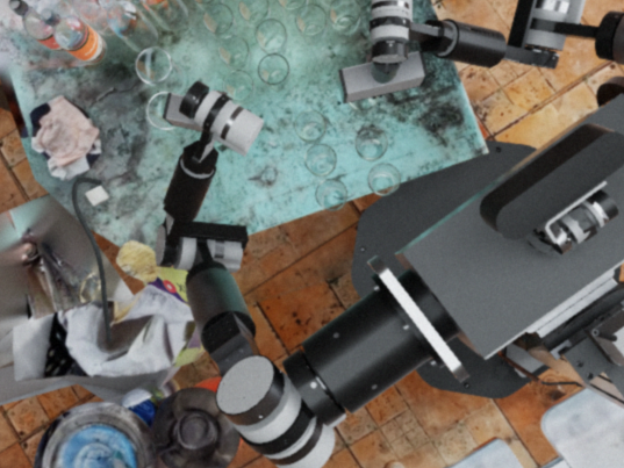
As seen in the photo, which lies farther from the camera: the bottle seen at (x=85, y=44) or the round container seen at (x=98, y=445)?
=> the round container
What's the camera depth reading for the surface at (x=72, y=172) in meters?
=> around 1.68 m
Between the surface at (x=386, y=73) and the surface at (x=618, y=322), which is further from where the shot was taken?
=> the surface at (x=386, y=73)
How far is the bottle seen at (x=85, y=44) located from the surface at (x=562, y=368) in meters?
=> around 1.04 m
Determine whether the surface at (x=562, y=368) or the surface at (x=477, y=329) is closer to the camera.
=> the surface at (x=477, y=329)
dist the round container seen at (x=98, y=445) to the surface at (x=554, y=438) in meters?
=> around 1.02 m
Judging by depth only, is the surface at (x=554, y=438) nearer to the viewer than the surface at (x=357, y=326)?
=> nope
